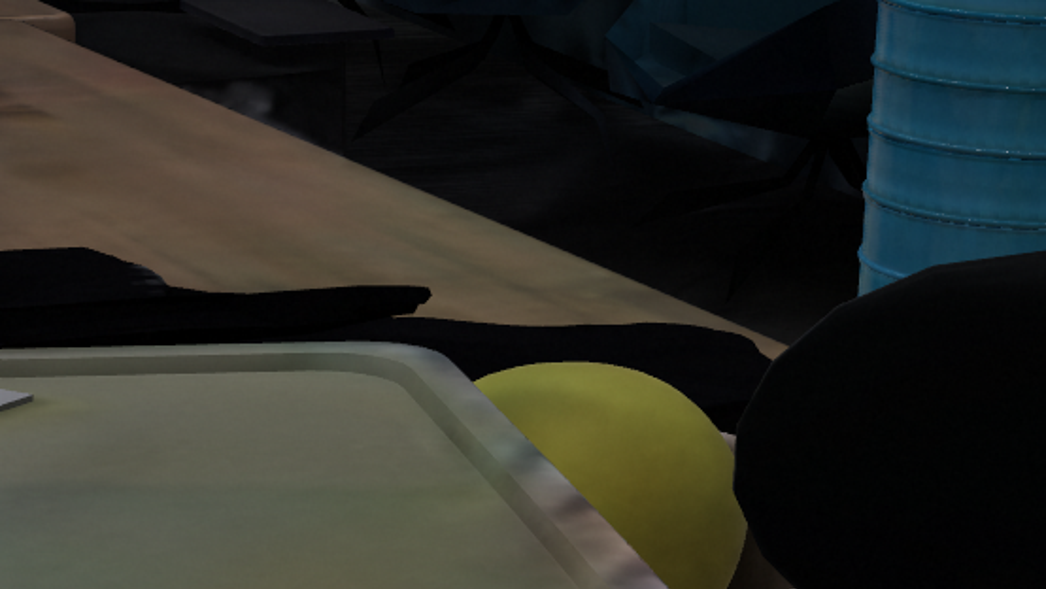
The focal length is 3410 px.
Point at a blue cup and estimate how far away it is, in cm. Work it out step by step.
Pixel: (1007, 65)
Edges: (1021, 94), (1024, 22)
Size in pixels = √((1024 - 1021)² + (94 - 22)²) = 72 px
Physical size ≈ 1.7 cm
Distance from the camera = focal length · physical size / size in pixels = 3410 · 1.7 / 72 = 80.5 cm
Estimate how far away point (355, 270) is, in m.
1.042
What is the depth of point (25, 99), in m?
1.304
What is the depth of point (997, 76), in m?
0.794
